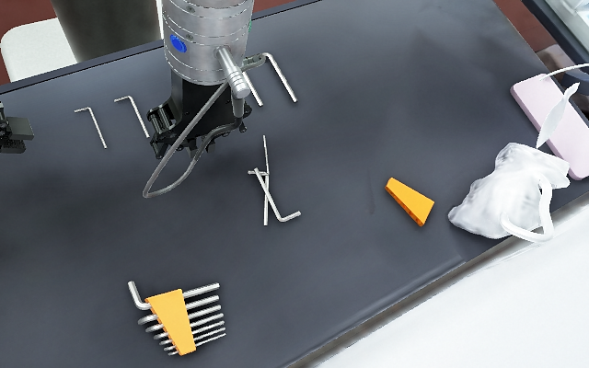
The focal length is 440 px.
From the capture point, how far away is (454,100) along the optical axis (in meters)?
0.58

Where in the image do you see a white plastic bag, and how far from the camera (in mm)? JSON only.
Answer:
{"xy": [520, 183], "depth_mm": 468}

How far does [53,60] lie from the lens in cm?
104.1

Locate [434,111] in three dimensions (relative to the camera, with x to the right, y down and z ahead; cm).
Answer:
(18.2, -9.4, 56.9)

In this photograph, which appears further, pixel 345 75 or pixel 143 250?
pixel 345 75

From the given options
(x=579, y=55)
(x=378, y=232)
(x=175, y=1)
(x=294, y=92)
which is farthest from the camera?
(x=579, y=55)

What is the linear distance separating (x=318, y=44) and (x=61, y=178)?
34.9 centimetres

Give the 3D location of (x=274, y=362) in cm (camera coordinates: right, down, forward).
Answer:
(-1.9, 17.1, 41.9)

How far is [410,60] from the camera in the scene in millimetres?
596

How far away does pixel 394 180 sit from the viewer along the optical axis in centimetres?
51.0

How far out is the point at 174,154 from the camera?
483 millimetres

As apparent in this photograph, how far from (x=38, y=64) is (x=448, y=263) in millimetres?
1012

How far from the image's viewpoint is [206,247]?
450 mm

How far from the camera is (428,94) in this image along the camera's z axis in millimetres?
578

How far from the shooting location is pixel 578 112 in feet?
2.01

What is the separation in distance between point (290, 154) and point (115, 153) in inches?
7.53

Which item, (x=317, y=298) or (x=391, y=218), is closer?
(x=317, y=298)

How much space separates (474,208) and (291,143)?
219mm
